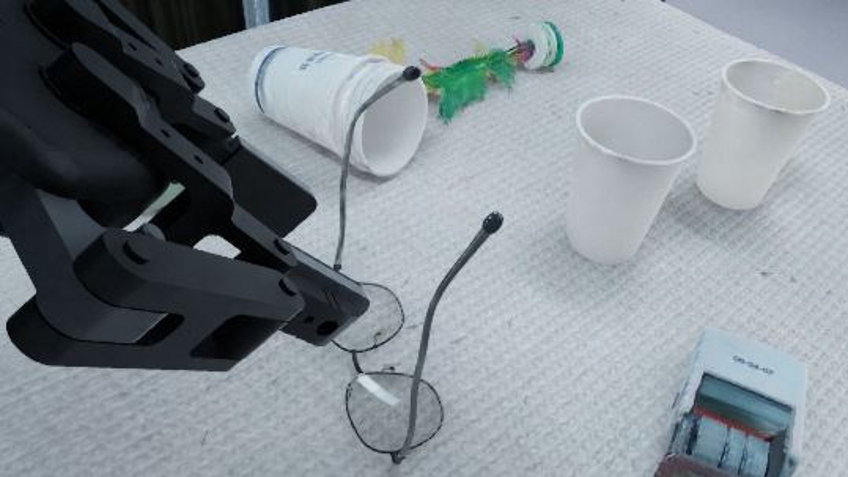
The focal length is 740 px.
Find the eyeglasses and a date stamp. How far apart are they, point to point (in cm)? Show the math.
Eyeglasses: at (387, 416), depth: about 37.7 cm
Date stamp: at (732, 386), depth: about 39.6 cm
Difference in the image plane: about 18.1 cm
Depth difference = 39.6 - 37.7 = 1.9 cm
Distance = sqrt(difference in the image plane^2 + depth difference^2) = sqrt(18.1^2 + 1.9^2) = 18.2 cm
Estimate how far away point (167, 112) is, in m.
0.20
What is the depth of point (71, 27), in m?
0.16
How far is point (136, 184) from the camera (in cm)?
15.6
